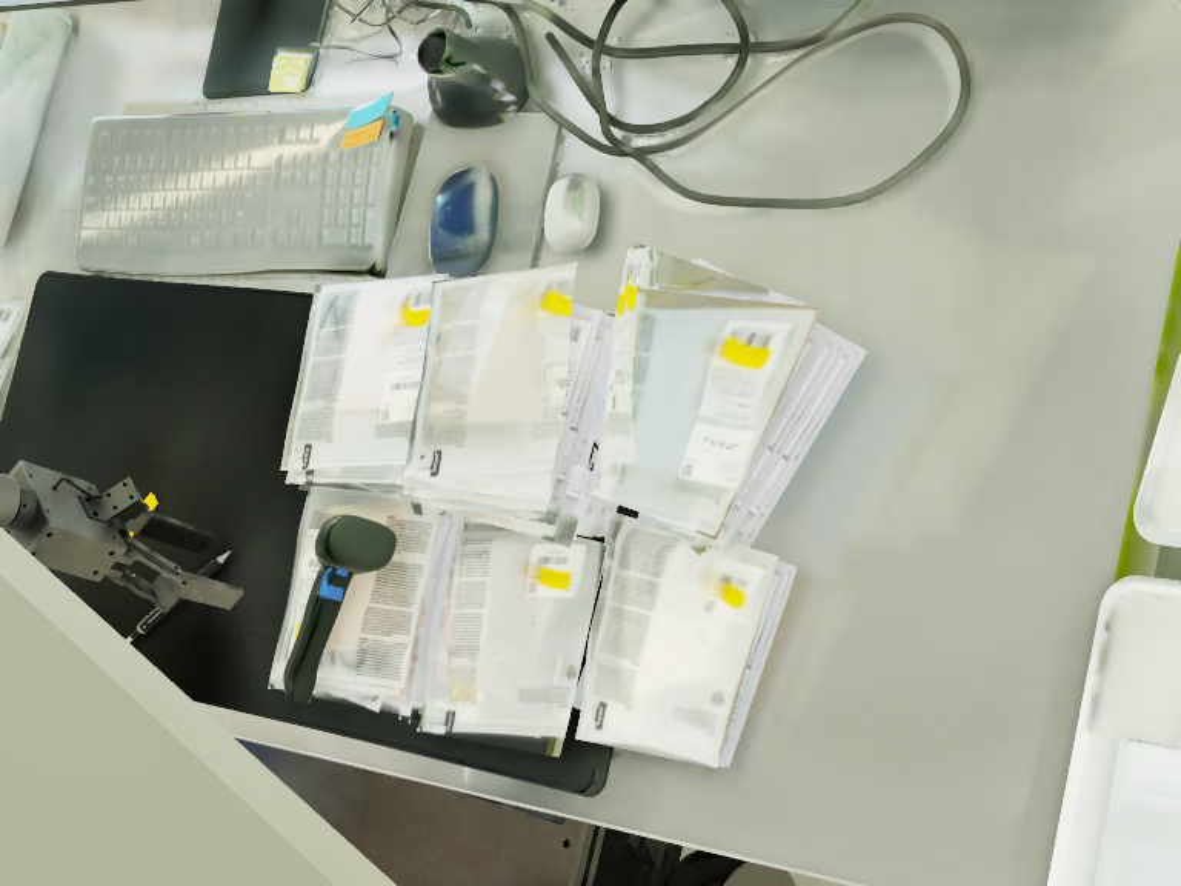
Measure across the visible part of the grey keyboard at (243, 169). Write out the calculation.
Actual size: about 16.0 cm
Endpoints: (242, 276), (244, 110)
Apparent size = sqrt((244 - 242)^2 + (276 - 110)^2) = 166 px
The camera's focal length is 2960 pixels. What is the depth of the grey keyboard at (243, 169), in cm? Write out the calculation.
Distance = focal length * actual size / apparent size = 2960 * 16.0 / 166 = 285.3 cm
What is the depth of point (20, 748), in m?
0.875
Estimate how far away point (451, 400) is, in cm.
245.2
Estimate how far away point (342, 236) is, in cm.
272.8
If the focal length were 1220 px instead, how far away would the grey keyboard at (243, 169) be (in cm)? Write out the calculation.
Distance = focal length * actual size / apparent size = 1220 * 16.0 / 166 = 117.6 cm
